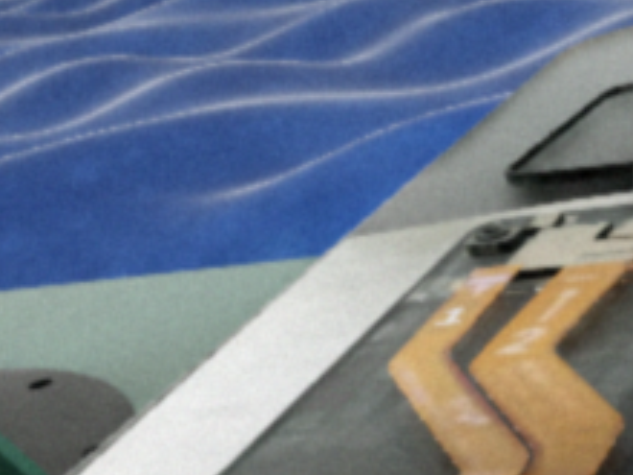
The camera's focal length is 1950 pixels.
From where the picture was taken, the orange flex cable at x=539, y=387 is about 31 cm away.
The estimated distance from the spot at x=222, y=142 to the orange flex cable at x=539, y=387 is 104 cm.
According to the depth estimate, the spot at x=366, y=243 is 45 cm from the camera.
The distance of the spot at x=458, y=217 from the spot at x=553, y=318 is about 12 cm.
